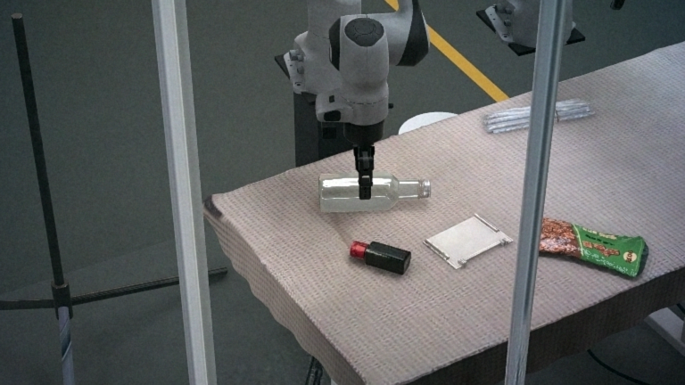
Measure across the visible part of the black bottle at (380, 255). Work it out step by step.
Actual size ~ 8.3 cm
Endpoints: (364, 251), (409, 264)
Apparent size = sqrt((409 - 364)**2 + (264 - 251)**2) = 47 px
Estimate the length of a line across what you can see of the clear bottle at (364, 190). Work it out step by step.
Actual size ~ 20.3 cm
Endpoints: (318, 193), (425, 188)
Apparent size = sqrt((425 - 318)**2 + (193 - 188)**2) = 107 px
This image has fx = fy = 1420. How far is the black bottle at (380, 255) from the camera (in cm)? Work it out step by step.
Distance = focal length * actual size / apparent size = 1420 * 8.3 / 47 = 250.8 cm
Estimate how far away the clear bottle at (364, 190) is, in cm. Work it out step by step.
Distance = focal length * actual size / apparent size = 1420 * 20.3 / 107 = 269.4 cm
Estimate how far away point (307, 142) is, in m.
3.116
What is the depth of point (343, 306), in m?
2.479
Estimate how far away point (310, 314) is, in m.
2.463
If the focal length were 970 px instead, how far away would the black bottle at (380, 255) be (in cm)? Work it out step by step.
Distance = focal length * actual size / apparent size = 970 * 8.3 / 47 = 171.3 cm
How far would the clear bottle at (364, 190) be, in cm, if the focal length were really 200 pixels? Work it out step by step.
Distance = focal length * actual size / apparent size = 200 * 20.3 / 107 = 37.9 cm
